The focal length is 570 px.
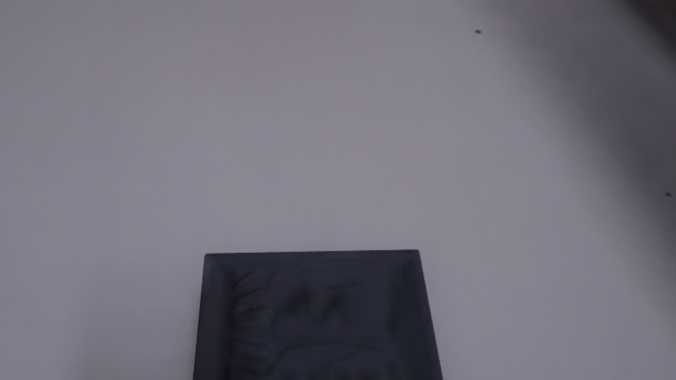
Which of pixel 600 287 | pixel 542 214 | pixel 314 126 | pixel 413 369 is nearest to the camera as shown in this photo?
pixel 413 369

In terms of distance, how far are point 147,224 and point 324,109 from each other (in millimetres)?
94

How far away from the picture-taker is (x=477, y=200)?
227mm

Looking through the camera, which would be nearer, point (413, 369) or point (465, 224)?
point (413, 369)

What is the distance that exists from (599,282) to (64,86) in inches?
9.36

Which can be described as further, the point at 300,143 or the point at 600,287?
the point at 300,143

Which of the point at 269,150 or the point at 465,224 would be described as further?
the point at 269,150

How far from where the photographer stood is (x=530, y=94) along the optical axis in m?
0.270

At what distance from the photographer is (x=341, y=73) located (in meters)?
0.275

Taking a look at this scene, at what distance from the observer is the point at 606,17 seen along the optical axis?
0.319m

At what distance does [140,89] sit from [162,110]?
19 mm

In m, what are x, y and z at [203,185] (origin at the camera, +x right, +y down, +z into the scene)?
(-0.054, -0.002, 0.224)

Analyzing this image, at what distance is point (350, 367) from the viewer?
123 mm

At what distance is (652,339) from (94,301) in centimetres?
18.4

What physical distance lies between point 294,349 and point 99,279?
0.100 m

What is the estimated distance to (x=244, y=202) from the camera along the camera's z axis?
0.220 metres

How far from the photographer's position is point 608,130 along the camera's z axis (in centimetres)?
25.6

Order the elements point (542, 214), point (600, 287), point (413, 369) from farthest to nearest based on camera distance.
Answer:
point (542, 214) → point (600, 287) → point (413, 369)

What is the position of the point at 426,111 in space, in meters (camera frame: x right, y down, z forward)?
(0.038, -0.034, 0.259)

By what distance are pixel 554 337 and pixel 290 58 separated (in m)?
0.171

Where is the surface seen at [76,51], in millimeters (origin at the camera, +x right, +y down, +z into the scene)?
(-130, -68, 278)

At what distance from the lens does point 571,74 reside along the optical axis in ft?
0.922

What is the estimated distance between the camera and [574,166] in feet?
0.792
